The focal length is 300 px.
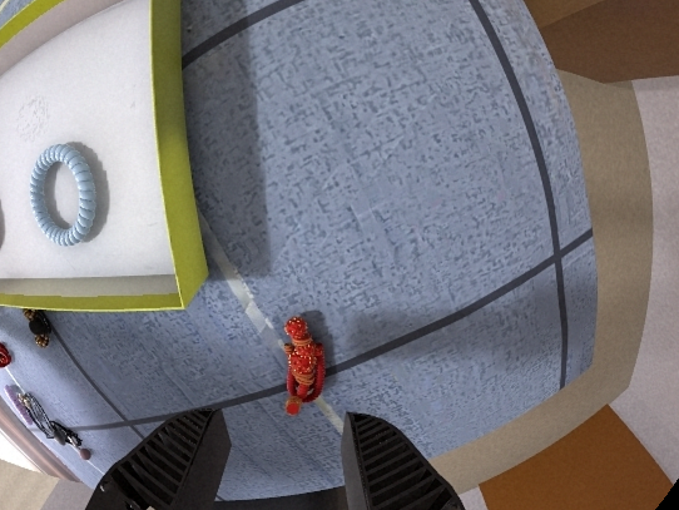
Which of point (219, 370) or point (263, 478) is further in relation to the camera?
point (263, 478)

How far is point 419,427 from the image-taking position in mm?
177

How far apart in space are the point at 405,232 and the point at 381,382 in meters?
0.087

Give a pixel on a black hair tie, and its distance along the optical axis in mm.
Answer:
(57, 437), 177 mm

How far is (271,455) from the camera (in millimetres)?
181

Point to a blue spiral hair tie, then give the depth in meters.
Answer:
(73, 156), 0.099 meters

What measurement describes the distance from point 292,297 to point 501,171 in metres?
0.116

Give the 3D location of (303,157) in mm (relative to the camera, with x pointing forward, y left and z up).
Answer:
(118, 14, 40)

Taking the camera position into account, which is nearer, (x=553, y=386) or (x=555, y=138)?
(x=555, y=138)

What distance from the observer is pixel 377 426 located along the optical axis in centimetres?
7.8

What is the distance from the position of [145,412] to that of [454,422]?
8.65 inches

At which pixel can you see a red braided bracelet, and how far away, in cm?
[298, 367], 13.6 cm

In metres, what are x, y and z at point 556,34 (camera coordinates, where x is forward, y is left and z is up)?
(0.355, -0.429, 0.405)

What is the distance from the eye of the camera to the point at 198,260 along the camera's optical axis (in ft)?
0.393

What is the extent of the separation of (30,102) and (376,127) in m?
0.202

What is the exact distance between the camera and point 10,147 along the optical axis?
3.83 inches

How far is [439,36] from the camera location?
103 mm

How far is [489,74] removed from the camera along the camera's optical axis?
109 mm

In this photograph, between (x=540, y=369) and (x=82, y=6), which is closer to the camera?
(x=82, y=6)

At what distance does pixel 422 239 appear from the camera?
133 millimetres
